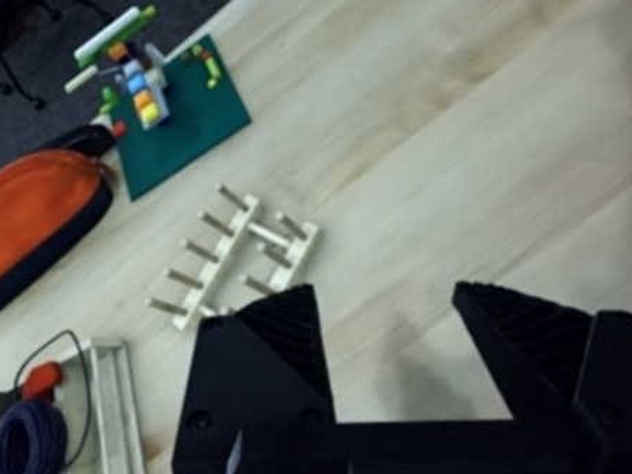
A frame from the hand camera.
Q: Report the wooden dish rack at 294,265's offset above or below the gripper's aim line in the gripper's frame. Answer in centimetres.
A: down: 9.2 centimetres
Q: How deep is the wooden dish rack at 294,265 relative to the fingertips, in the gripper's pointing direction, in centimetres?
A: 14.3 centimetres
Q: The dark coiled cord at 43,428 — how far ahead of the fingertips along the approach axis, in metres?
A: 0.074 metres
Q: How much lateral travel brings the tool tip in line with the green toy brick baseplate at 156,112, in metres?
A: left: 0.163 metres
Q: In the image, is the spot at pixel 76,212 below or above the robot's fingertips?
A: above
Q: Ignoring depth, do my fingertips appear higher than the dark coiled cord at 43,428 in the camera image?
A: yes
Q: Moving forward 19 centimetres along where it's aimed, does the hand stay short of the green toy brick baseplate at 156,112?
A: yes
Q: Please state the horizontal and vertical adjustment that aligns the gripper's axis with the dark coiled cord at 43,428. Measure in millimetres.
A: left: 233 millimetres, down: 195 millimetres
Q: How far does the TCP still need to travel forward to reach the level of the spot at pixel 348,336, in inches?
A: 3.8 inches
